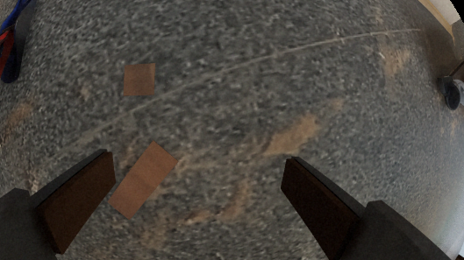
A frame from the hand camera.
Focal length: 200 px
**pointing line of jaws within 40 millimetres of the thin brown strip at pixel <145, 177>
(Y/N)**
N

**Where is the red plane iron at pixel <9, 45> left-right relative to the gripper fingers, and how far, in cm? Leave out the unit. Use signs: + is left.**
+24

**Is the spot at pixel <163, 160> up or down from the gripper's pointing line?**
down

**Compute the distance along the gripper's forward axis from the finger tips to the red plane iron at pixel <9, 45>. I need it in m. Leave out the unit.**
0.10

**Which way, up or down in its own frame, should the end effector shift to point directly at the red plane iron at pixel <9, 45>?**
up

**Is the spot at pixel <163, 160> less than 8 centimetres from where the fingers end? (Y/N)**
N

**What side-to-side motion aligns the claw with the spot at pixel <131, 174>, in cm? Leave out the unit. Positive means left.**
+7

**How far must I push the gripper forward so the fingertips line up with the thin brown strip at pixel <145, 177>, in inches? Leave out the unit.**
4

